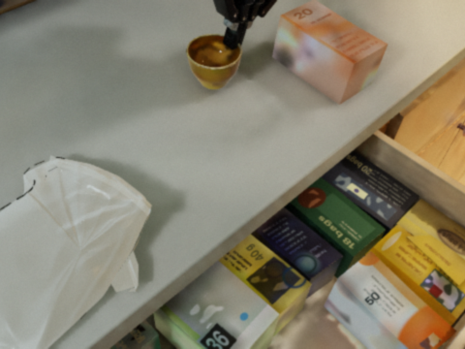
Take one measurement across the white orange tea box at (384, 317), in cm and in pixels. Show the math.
Real size ≈ 9.9 cm
Endpoints: (361, 343), (411, 289)
Size in pixels = √((411 − 361)² + (343 − 289)²) = 74 px
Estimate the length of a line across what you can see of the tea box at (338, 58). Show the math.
Real size ≈ 15.1 cm
Endpoints: (279, 22), (373, 80)
Size in pixels = √((373 − 279)² + (80 − 22)²) = 110 px
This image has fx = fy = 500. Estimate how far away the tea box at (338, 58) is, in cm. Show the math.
Distance from the camera = focal length × real size / size in pixels = 500 × 15.1 / 110 = 68.6 cm
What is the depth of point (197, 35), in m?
0.758
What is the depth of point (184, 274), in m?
0.505
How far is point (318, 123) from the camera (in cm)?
64.3
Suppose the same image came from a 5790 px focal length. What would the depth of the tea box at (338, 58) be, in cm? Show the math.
Distance from the camera = focal length × real size / size in pixels = 5790 × 15.1 / 110 = 794.8 cm
